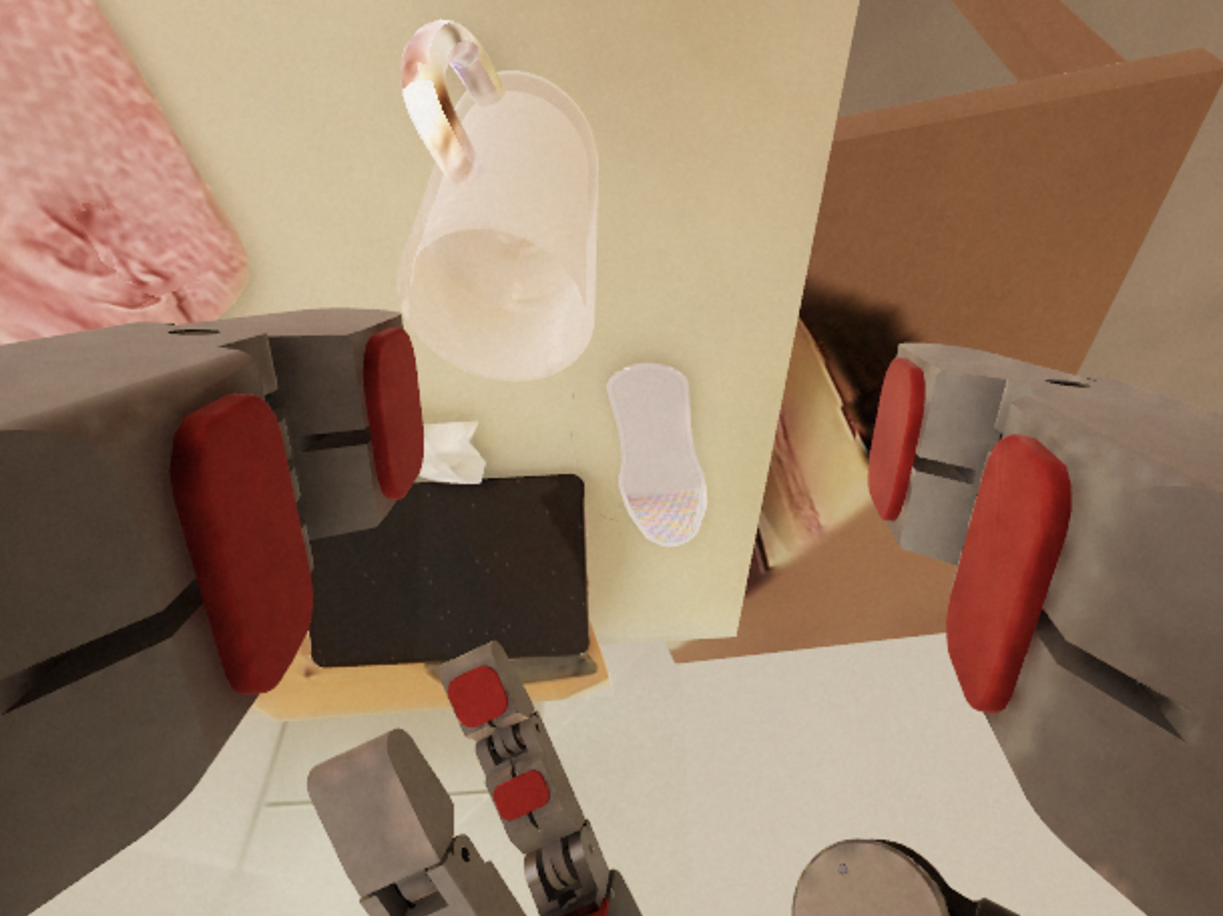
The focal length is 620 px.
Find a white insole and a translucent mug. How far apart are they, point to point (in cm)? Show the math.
White insole: at (667, 503), depth ≈ 59.3 cm
Translucent mug: at (501, 282), depth ≈ 31.3 cm
Gap across the image ≈ 12.6 cm
Depth gap = 59.3 - 31.3 = 28.0 cm
Straight-line distance = sqrt(gap across the image^2 + depth gap^2) = sqrt(12.6^2 + 28.0^2) = 30.7 cm
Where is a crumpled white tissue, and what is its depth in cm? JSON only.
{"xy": [446, 448], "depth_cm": 48.9}
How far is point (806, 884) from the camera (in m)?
0.312
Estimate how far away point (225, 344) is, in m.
0.076
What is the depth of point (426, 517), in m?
0.549
